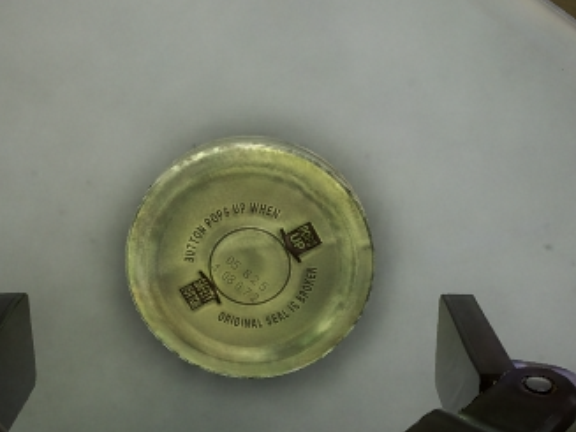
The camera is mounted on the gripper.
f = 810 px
1. Depth estimate for pixel <249, 350>, please. Reply in plain English.
I'd estimate 22.1 cm.
2. I'd like the distance from the camera to the round yellow disc at <284, 295>. Reply in plain English.
21.6 cm from the camera.
3. How far into the scene is pixel <508, 379>, counting from the camera? Reply in plain English.
Somewhere near 12.6 cm.
4. In terms of distance to the camera, which is greater: pixel <501, 379> or pixel <7, 300>? Reply in plain English.
Pixel <7, 300>.
5. Tell me the distance from the camera to pixel <243, 194>. Reply in plain English.
The camera is 20.8 cm from pixel <243, 194>.
6. Distance of pixel <7, 300> relative to the round yellow disc at <284, 295>? Reply in plain English.
About 7.8 cm.
7. how far pixel <508, 379> from pixel <249, 350>
Reply in plain English.
Around 10.5 cm, point to point.
